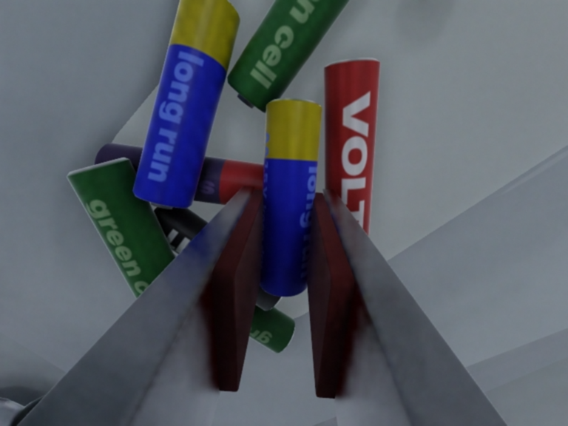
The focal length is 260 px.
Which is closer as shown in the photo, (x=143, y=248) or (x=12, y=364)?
(x=143, y=248)

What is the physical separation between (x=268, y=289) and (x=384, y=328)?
45mm

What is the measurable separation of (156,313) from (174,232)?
56 millimetres

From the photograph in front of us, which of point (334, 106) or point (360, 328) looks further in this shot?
point (334, 106)

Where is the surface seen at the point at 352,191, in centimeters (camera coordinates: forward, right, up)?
(7.1, 1.9, 0.6)

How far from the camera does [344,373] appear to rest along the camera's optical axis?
0.119ft

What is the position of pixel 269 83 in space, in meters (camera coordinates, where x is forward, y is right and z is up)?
(0.062, -0.003, 0.031)

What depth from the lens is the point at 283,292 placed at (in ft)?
0.218

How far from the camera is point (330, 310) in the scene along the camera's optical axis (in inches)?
1.38

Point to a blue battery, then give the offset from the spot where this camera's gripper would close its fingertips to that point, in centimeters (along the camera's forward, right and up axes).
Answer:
[299, 140], offset (-1.7, 0.3, 2.1)

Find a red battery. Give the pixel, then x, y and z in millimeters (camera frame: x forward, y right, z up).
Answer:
[352, 176], at (69, 18, 10)

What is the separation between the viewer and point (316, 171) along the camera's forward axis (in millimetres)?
65

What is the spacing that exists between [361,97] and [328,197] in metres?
0.025

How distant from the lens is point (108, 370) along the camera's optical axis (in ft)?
0.065

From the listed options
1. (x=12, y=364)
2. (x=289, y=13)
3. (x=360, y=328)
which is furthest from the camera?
(x=12, y=364)

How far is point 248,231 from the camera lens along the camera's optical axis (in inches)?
1.80

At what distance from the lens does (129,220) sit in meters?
0.064

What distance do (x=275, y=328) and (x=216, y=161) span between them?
6.2 centimetres

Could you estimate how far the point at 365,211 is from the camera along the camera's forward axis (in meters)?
0.074
